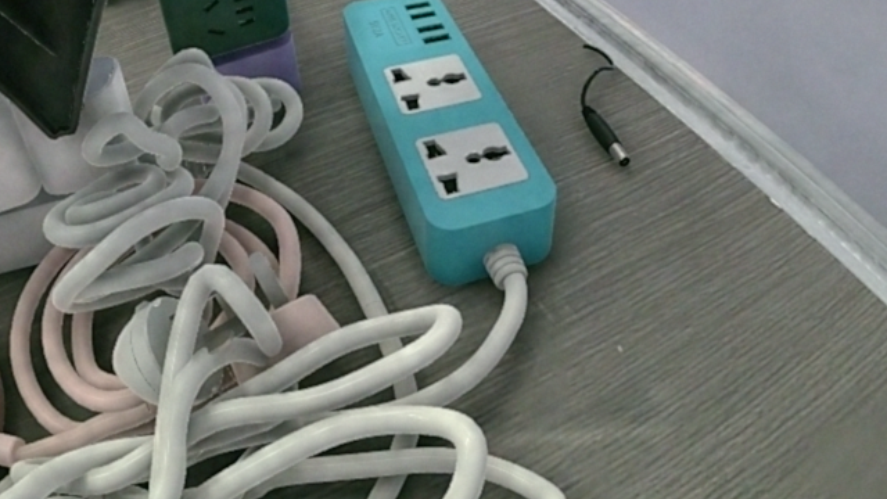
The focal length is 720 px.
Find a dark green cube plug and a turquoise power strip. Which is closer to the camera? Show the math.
Dark green cube plug: at (215, 15), depth ≈ 29.3 cm
Turquoise power strip: at (441, 180), depth ≈ 26.3 cm
Comparison: 26.3 < 29.3
Closer to the camera: turquoise power strip
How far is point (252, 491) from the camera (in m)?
0.192
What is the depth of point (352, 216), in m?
0.287
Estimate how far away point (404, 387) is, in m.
0.224
